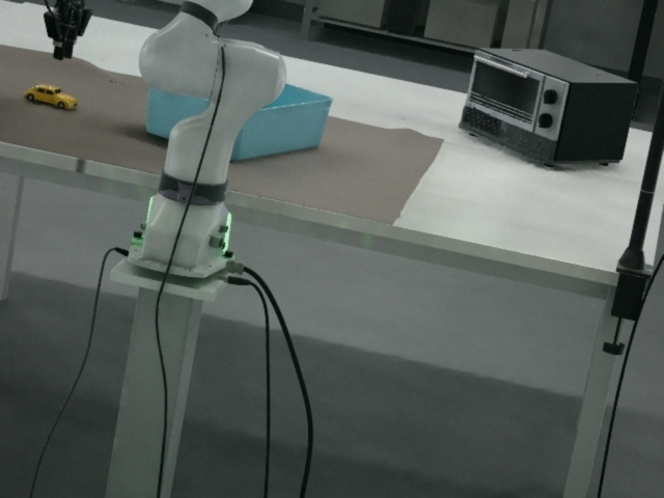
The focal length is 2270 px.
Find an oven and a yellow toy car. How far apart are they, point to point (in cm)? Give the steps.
Oven: at (574, 112), depth ≈ 477.9 cm
Yellow toy car: at (50, 97), depth ≈ 452.6 cm
Offset across the image ≈ 106.9 cm
Depth offset = 477.9 − 452.6 = 25.3 cm
Total distance = √(offset across the image² + depth offset²) = √(106.9² + 25.3²) = 109.9 cm
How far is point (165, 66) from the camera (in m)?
3.879
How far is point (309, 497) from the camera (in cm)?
479.2
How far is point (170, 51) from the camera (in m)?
3.879
